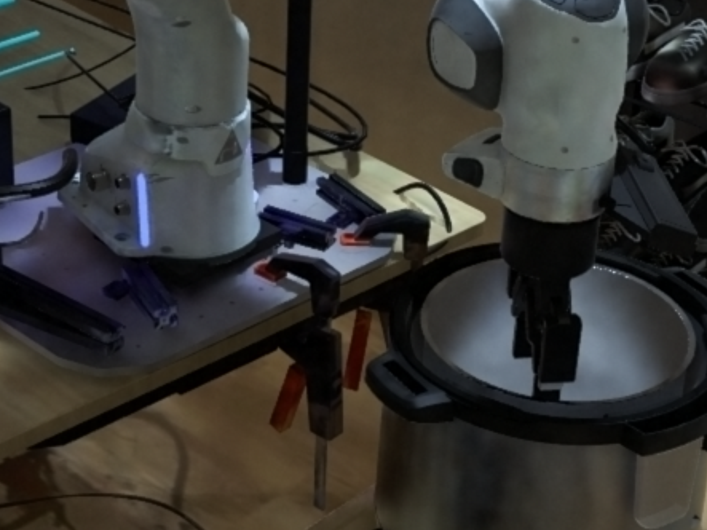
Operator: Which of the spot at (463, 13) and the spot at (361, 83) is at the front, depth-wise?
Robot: spot at (463, 13)
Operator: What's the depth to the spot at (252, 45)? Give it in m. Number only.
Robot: 3.24
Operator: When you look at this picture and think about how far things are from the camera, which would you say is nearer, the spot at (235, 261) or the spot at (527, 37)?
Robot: spot at (527, 37)
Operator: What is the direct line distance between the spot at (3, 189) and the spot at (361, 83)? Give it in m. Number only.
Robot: 1.38
